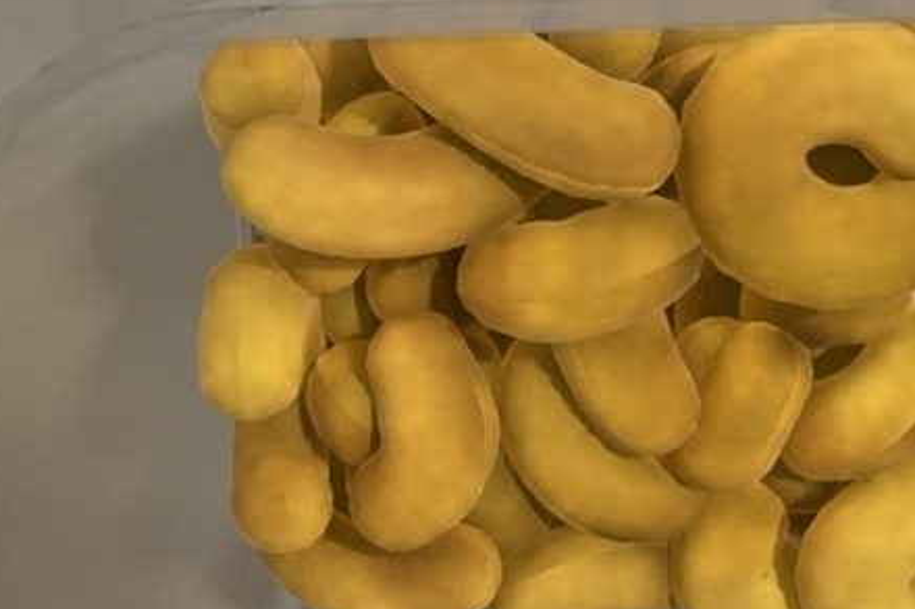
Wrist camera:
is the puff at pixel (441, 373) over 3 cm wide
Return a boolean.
false
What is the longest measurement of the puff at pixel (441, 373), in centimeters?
3.0 cm
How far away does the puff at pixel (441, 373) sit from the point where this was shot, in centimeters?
24.9 cm
